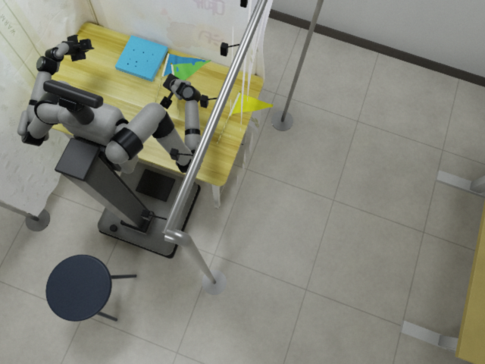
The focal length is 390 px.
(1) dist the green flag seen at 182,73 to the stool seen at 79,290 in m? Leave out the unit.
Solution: 1.18
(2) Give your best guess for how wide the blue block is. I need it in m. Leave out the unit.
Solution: 0.20
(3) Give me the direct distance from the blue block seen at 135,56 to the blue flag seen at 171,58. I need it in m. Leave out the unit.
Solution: 0.18
